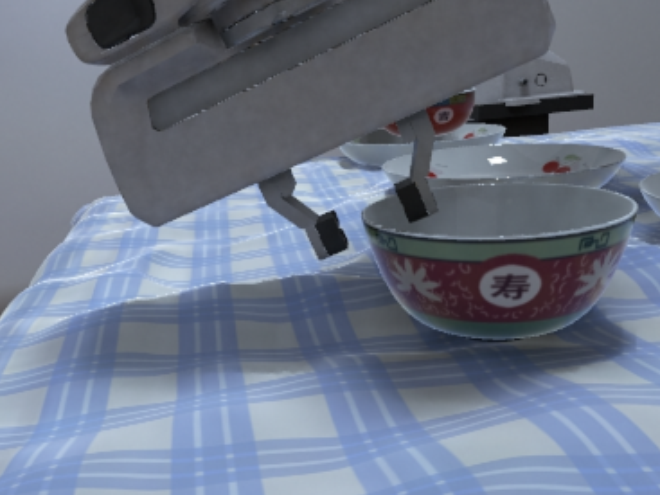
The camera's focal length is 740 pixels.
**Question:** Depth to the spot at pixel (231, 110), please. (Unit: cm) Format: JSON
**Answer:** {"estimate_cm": 32.5}

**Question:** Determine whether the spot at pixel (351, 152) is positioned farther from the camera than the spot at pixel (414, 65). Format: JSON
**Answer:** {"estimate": true}

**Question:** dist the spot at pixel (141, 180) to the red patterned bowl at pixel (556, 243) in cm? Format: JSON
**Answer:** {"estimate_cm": 17.8}

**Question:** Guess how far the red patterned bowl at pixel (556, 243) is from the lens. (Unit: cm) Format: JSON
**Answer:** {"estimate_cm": 29.1}

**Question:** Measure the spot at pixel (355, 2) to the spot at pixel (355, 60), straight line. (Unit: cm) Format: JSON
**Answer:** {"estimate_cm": 2.3}

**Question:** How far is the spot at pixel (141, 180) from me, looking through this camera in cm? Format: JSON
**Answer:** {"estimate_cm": 33.2}

